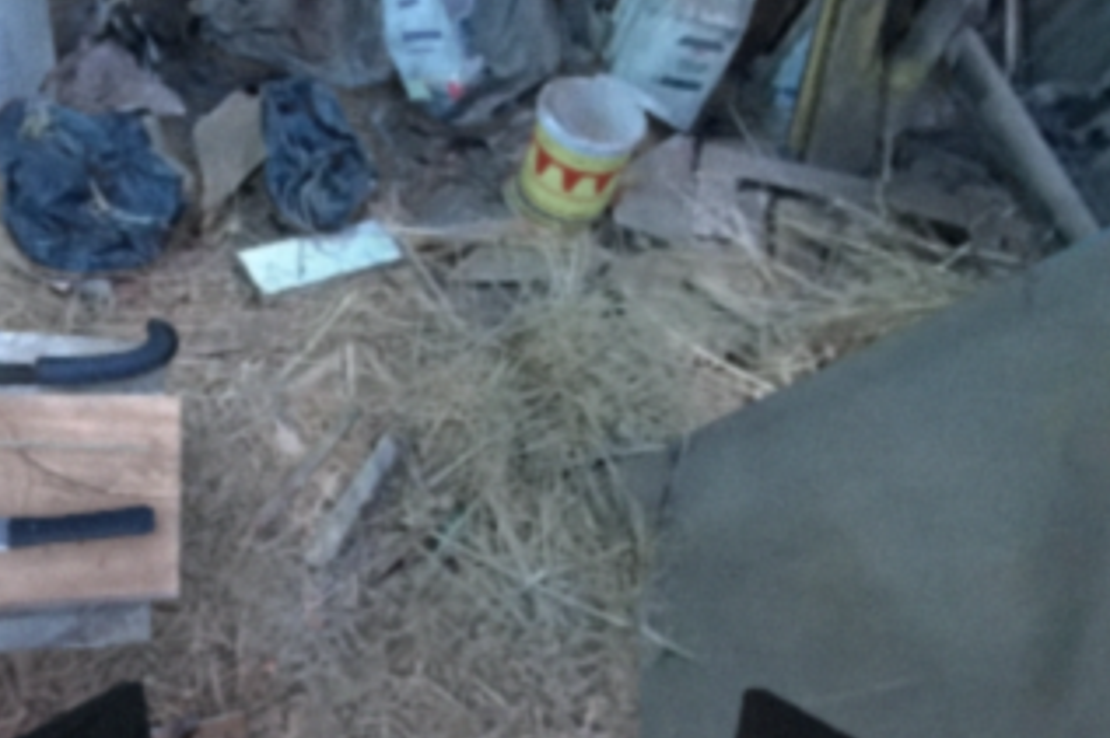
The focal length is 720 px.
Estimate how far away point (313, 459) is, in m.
0.910
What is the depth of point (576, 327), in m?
1.010
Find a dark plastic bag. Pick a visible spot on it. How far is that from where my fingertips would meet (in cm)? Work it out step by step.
Where the fingertips would meet: pixel (443, 719), depth ≈ 10.9 cm
Dark plastic bag: pixel (47, 159), depth ≈ 90.0 cm
Forward = object depth - fingertip depth = 90.0 - 10.9 = 79.1 cm
Right of the fingertips ≈ -50.6 cm
Down from the fingertips ≈ -38.4 cm
Straight-line distance = √(forward² + right² + down²) = √(79.1² + (-50.6)² + (-38.4)²) = 101.4 cm
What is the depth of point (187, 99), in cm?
116.6
